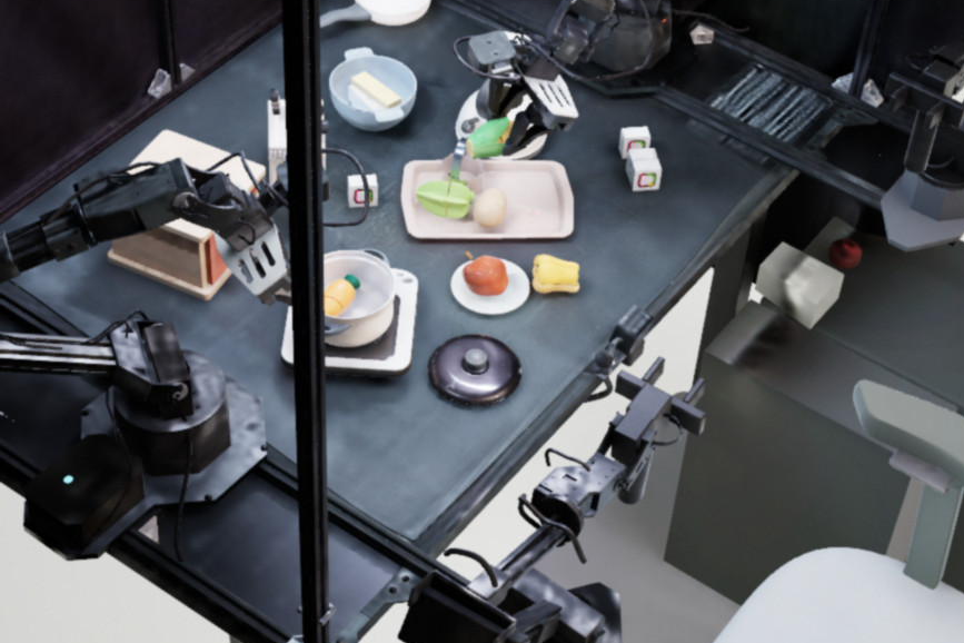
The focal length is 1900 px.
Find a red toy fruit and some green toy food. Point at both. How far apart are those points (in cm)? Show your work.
Red toy fruit: pixel (487, 268), depth ≈ 234.6 cm
Green toy food: pixel (445, 199), depth ≈ 244.7 cm
Difference in the image plane ≈ 10.9 cm
Depth difference = 244.7 - 234.6 = 10.1 cm
Total distance = √(difference in the image plane² + depth difference²) = √(10.9² + 10.1²) = 14.9 cm
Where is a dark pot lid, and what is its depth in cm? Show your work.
Pixel: (458, 372)
Edges: (428, 363), (521, 377)
Apparent size = √((521 - 428)² + (377 - 363)²) = 94 px
Physical size ≈ 11.3 cm
Distance from the camera = focal length × physical size / apparent size = 1900 × 11.3 / 94 = 228.4 cm
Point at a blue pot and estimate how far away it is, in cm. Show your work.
Pixel: (358, 60)
Edges: (332, 71), (410, 110)
Apparent size = √((410 - 332)² + (110 - 71)²) = 87 px
Physical size ≈ 12.3 cm
Distance from the camera = focal length × physical size / apparent size = 1900 × 12.3 / 87 = 268.6 cm
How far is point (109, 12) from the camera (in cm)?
243.2
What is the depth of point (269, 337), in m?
2.305
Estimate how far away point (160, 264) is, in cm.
233.9
